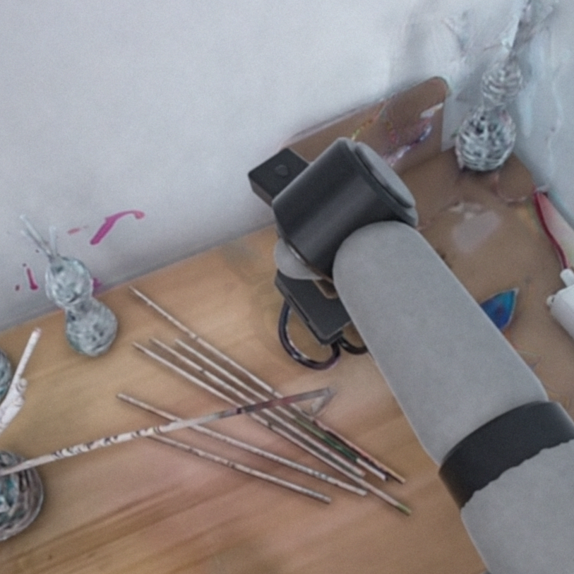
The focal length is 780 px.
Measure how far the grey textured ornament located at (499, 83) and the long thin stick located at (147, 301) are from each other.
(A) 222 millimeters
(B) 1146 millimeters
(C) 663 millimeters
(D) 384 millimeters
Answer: D
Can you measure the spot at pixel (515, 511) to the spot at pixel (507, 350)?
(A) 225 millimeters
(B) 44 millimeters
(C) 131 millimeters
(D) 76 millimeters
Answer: D
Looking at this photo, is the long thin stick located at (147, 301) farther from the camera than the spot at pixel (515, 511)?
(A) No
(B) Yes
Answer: B
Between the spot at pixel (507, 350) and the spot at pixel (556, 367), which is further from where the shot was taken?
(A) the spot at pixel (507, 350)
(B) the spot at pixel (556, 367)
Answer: B
